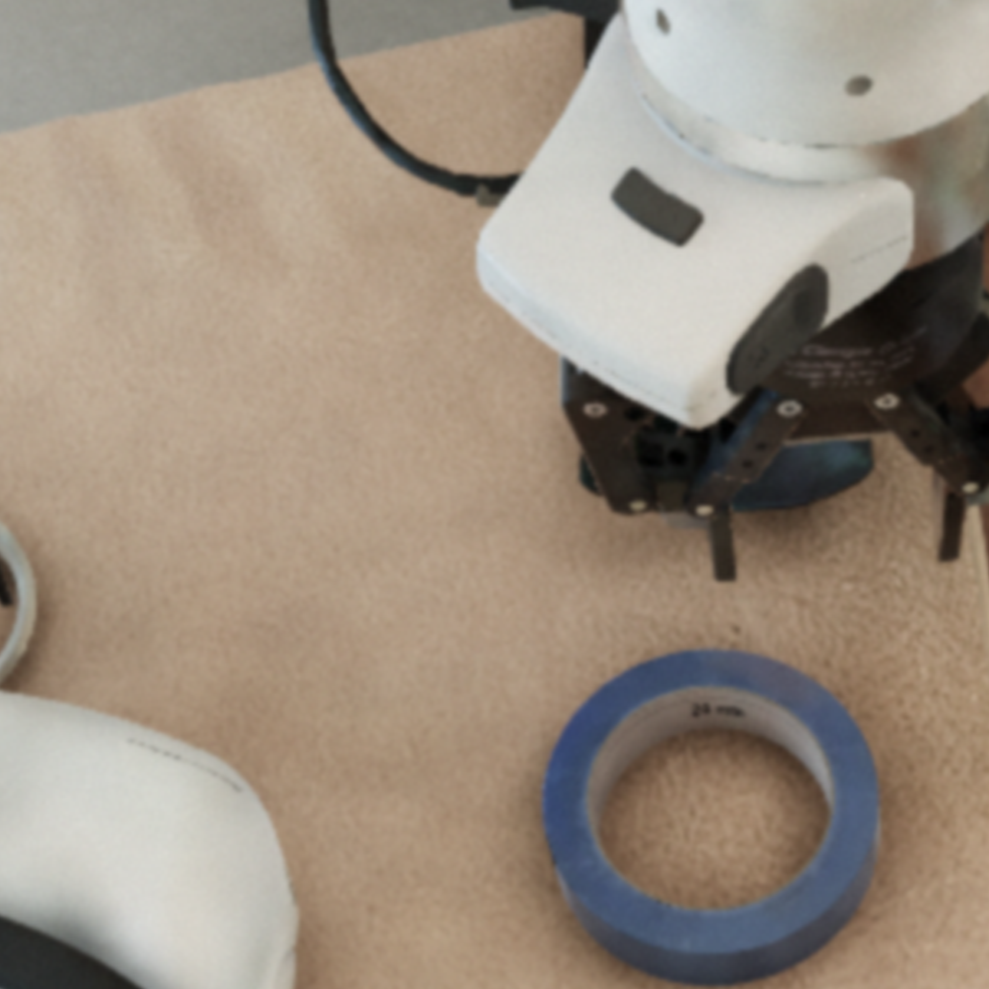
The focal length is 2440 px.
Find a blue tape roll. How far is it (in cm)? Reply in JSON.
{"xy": [635, 918], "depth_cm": 76.9}
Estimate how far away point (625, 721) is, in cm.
80.3
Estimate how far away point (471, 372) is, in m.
0.907
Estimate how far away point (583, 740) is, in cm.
80.0
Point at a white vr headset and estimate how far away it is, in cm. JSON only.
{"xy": [185, 947], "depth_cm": 70.4}
